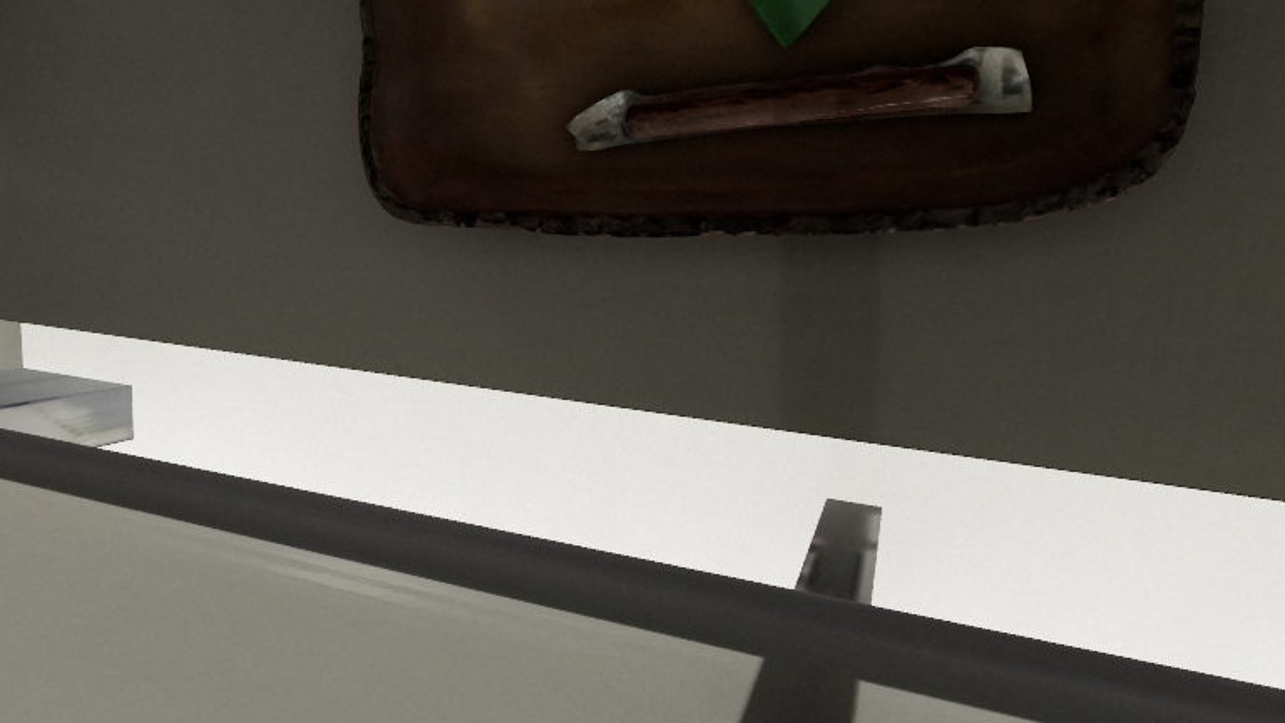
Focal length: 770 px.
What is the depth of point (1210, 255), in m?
0.397
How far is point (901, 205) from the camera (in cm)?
40.1
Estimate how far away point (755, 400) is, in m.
0.486
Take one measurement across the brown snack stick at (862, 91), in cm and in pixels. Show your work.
True size ≈ 24.9 cm
Edge pixels: (573, 117), (1028, 77)
Size in pixels = √((1028 − 573)² + (117 − 77)²) = 457 px
